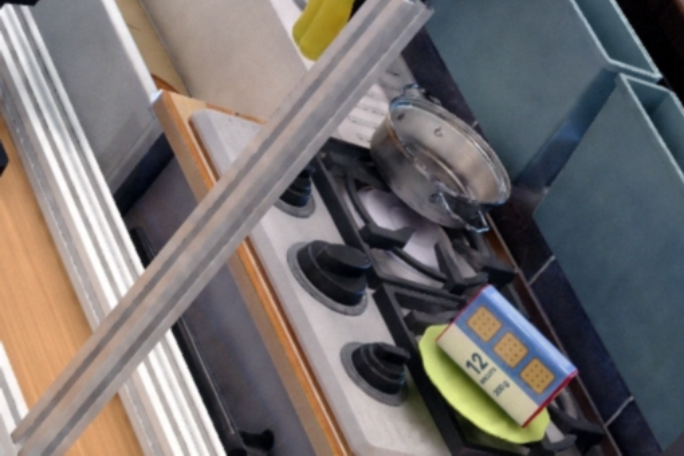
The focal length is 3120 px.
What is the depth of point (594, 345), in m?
2.025
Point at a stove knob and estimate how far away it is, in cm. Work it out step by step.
Pixel: (319, 267)
Edges: (296, 255), (367, 284)
Apparent size = √((367 − 296)² + (284 − 255)²) = 77 px
Actual size ≈ 4.8 cm
Distance from the camera = focal length × actual size / apparent size = 3120 × 4.8 / 77 = 194.5 cm
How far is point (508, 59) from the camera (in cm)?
208.8
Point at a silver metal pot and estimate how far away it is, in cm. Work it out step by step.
Pixel: (456, 187)
Edges: (384, 119), (490, 209)
Apparent size = √((490 − 384)² + (209 − 119)²) = 139 px
Actual size ≈ 8.8 cm
Distance from the camera = focal length × actual size / apparent size = 3120 × 8.8 / 139 = 197.5 cm
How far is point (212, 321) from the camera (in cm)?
190.9
